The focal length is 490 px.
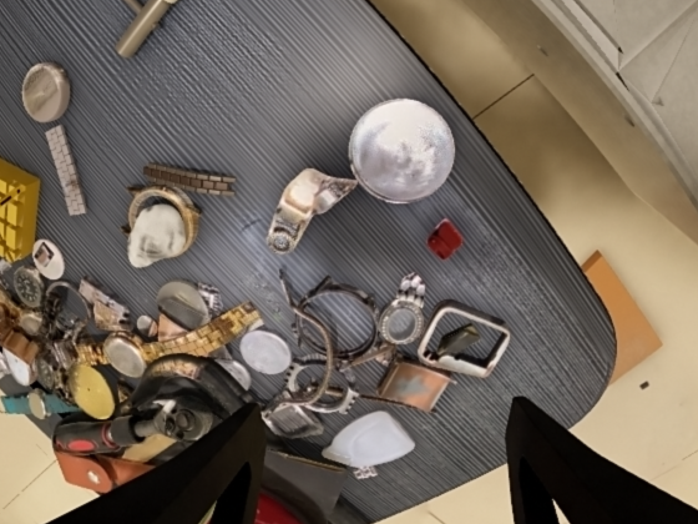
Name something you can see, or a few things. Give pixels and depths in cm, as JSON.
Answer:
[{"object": "white faced watch", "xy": [19, 369], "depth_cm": 28.6}, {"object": "gold metal watch", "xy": [233, 326], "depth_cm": 25.4}, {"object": "large silver disc", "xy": [403, 165], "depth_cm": 20.5}]

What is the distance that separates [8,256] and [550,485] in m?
0.297

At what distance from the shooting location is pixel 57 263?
0.862 feet

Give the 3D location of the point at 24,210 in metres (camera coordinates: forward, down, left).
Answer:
(0.237, -0.030, 0.187)

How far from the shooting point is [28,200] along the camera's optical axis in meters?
0.237

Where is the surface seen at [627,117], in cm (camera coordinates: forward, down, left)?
(21.1, -7.4, -14.0)

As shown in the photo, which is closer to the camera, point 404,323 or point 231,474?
point 231,474

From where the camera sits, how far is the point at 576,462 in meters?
0.071

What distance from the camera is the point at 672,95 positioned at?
0.189 meters

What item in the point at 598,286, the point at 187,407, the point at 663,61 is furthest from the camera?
the point at 598,286

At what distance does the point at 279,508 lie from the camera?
286 mm

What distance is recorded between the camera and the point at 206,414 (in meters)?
0.258

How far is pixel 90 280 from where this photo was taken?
262mm

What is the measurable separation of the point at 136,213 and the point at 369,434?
179mm

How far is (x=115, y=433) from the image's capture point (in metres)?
0.269

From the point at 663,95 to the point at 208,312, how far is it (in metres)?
0.258

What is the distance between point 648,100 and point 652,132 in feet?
0.052

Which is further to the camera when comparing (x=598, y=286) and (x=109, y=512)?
(x=598, y=286)
